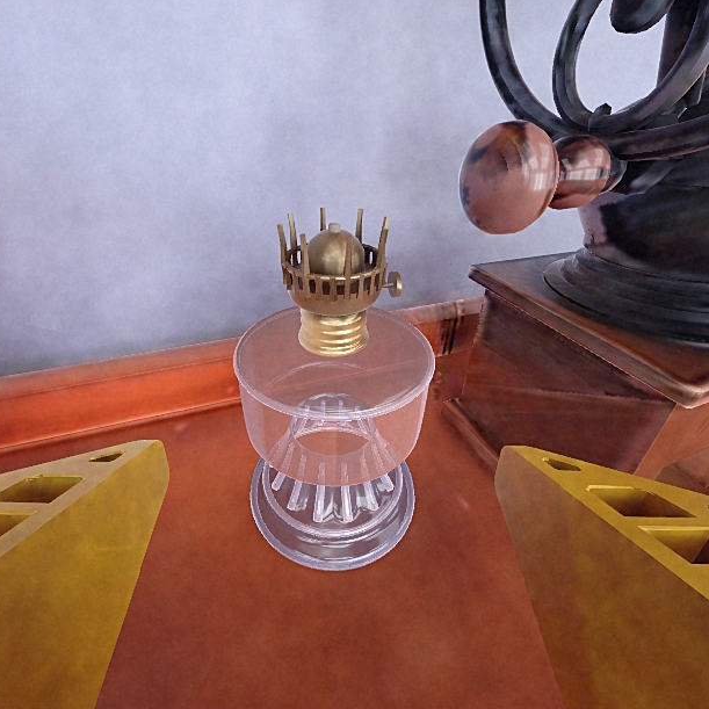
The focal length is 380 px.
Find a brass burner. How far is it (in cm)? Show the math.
Position in the image: (328, 296)
Endpoints: (333, 222), (353, 352)
Size in the image = √((353 - 333)² + (352 - 222)²) = 132 px
Actual size ≈ 4.0 cm
Depth = focal length × actual size / size in the image = 380 × 4.0 / 132 = 11.5 cm
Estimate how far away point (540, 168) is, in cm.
7.8
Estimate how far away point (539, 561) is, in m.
0.078
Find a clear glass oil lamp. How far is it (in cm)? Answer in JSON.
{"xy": [319, 445], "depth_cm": 11.0}
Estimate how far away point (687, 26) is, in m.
0.088
